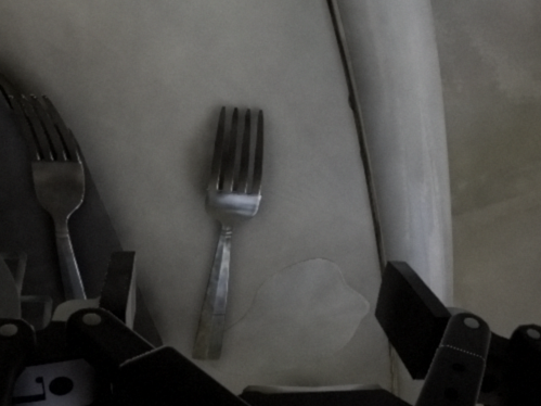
whether the spot at pixel (24, 326) is farther from the viewer than the spot at pixel (485, 27)
Nope
Quick one: the spot at pixel (7, 15) or the silver fork at (215, 303), which is farther out from the camera?
The silver fork at (215, 303) sits farther back.
For this image, is the spot at pixel (201, 68) less than 17 cm away from the camera?
Nope
